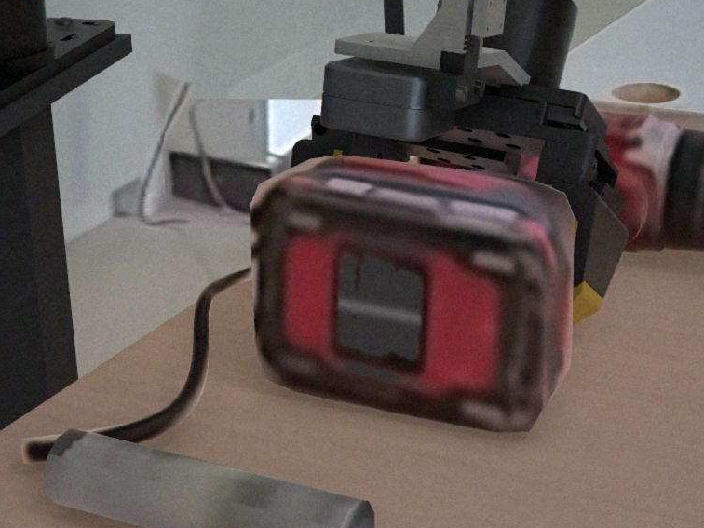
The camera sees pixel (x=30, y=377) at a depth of 46.0 in.
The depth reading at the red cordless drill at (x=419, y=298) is 25.7 in.
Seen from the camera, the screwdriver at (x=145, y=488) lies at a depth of 23.3 in.
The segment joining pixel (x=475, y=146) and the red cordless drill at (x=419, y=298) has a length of 4.7 in.
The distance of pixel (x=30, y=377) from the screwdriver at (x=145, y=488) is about 23.4 in.
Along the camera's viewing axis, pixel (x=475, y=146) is 29.5 in out.
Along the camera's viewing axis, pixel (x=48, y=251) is 45.3 in out.
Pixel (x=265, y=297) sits 26.9 in from the camera.
